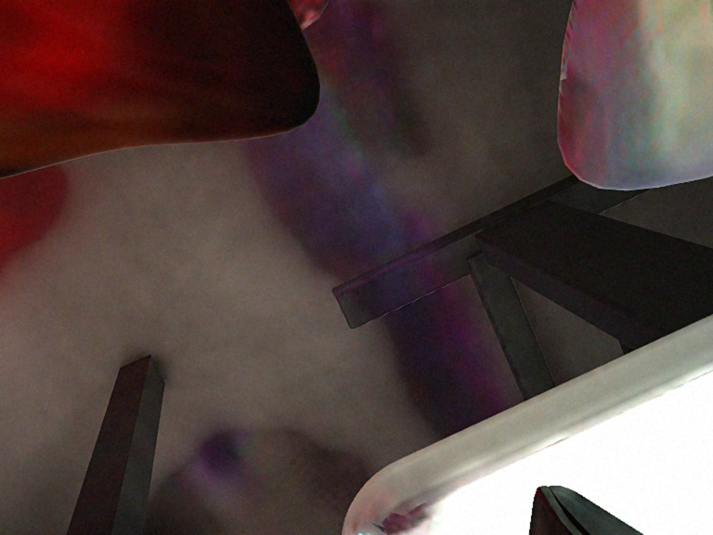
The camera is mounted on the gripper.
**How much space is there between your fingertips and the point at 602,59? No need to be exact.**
about 0.24 meters

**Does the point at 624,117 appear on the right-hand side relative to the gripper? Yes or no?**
yes

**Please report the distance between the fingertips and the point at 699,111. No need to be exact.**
about 0.25 meters

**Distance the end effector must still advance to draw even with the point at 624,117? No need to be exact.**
about 0.20 meters

